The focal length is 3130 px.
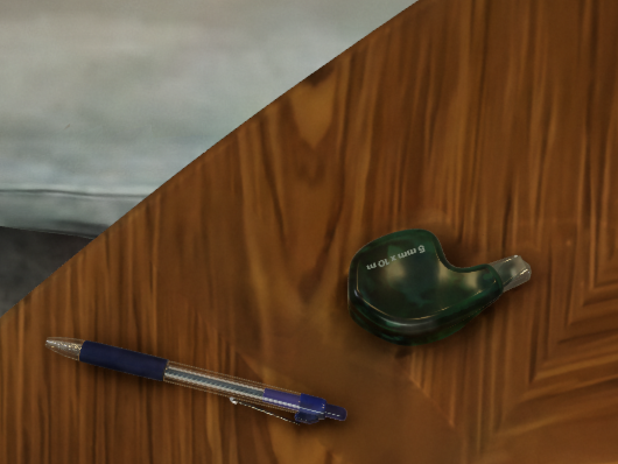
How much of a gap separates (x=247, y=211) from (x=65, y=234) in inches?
20.82

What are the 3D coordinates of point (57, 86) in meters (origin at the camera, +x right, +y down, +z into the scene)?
(-0.146, -0.084, 1.824)

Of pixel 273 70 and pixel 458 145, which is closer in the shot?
pixel 458 145

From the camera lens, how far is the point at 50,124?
71.91 inches

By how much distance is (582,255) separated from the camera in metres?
1.452

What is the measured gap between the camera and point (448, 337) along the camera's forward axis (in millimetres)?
1435

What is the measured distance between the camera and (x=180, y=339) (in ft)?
4.703

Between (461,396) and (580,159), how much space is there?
133 mm

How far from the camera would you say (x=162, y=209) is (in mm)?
1460

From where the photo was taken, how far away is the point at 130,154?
72.42 inches

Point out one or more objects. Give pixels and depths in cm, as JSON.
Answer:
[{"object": "clear blue pen", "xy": [306, 406], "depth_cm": 141.0}]

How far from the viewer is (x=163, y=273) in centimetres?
144.7

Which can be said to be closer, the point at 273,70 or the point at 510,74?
the point at 510,74

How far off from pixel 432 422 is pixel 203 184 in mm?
158

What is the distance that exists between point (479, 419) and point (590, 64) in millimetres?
189

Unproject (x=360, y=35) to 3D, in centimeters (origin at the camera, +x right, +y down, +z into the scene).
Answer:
(3.0, -11.5, 182.9)

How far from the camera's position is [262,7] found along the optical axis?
1830 mm
